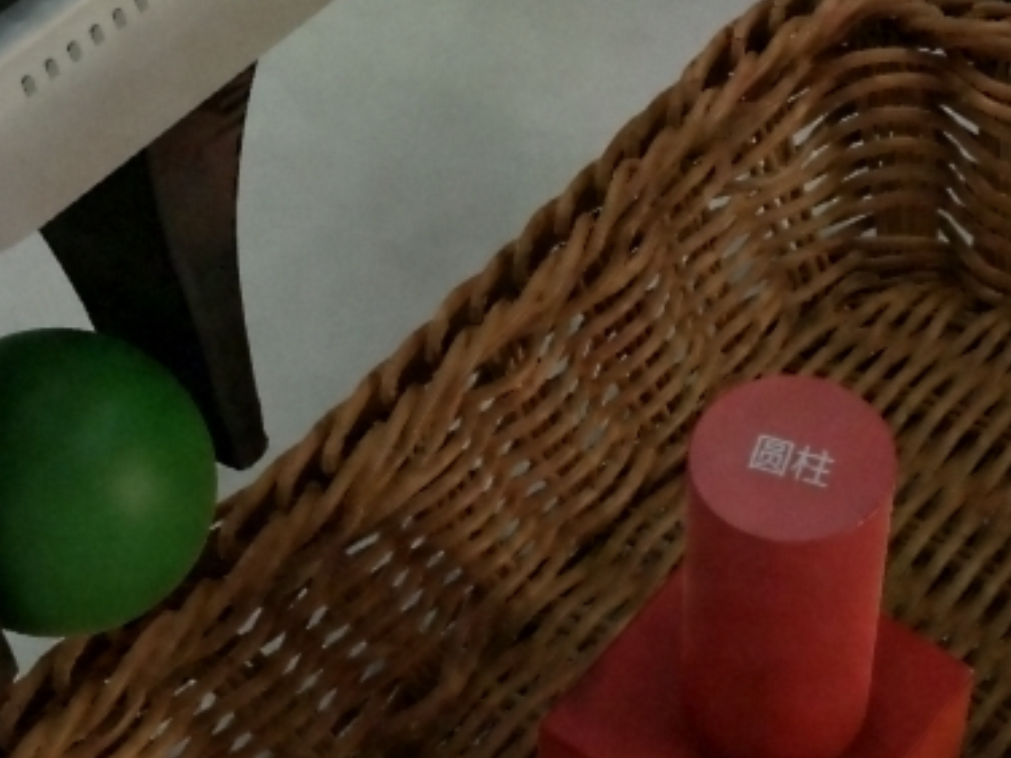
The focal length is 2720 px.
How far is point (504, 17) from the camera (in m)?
0.602
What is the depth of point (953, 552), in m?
0.493
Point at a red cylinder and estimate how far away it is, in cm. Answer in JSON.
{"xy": [751, 479], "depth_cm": 36.6}
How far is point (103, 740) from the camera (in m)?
0.421
